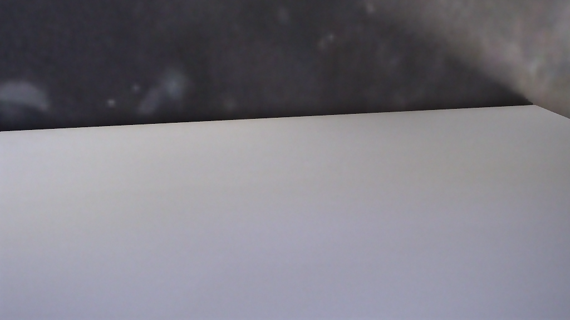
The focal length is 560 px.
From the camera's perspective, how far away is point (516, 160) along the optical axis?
0.262 feet

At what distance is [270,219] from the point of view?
6.0cm

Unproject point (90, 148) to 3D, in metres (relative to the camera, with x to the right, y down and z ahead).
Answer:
(-0.035, -0.002, 0.101)

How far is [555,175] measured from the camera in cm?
7.3

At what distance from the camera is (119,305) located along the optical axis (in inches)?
1.71

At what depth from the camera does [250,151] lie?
3.60 inches

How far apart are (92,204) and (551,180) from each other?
0.057m

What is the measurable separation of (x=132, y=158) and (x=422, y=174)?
4.6 centimetres

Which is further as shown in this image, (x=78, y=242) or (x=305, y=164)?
(x=305, y=164)

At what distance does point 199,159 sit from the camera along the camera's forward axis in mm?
88

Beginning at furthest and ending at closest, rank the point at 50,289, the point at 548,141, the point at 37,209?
the point at 548,141 > the point at 37,209 > the point at 50,289

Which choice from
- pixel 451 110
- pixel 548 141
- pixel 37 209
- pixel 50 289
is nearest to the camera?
pixel 50 289

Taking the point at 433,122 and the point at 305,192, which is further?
the point at 433,122

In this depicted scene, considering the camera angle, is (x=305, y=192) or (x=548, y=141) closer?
(x=305, y=192)

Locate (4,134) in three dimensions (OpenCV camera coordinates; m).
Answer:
(-0.060, -0.006, 0.119)

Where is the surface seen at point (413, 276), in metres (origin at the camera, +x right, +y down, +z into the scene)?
(0.011, 0.010, 0.047)

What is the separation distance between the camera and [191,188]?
7.3 centimetres

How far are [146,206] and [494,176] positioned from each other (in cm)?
4.4

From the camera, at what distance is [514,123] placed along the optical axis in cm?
10.3

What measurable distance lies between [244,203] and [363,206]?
0.014 metres

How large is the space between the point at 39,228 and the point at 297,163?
1.43 inches

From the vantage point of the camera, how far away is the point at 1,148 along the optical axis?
105mm
